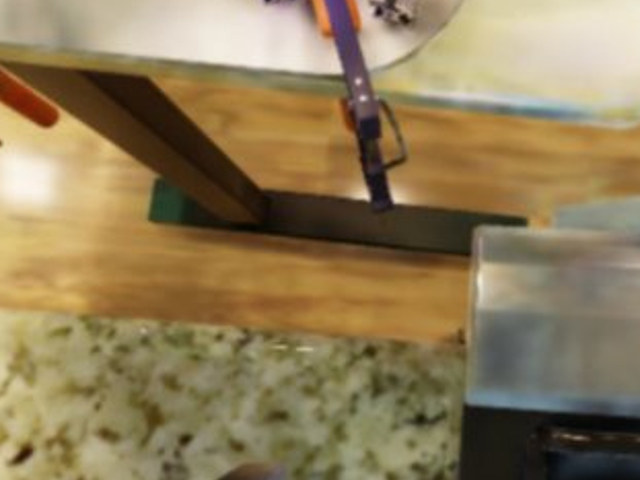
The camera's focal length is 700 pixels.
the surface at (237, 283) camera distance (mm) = 1294
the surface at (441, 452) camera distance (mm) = 319
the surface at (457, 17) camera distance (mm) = 410
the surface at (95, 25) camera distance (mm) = 439
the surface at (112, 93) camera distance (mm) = 699
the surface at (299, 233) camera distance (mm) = 1260
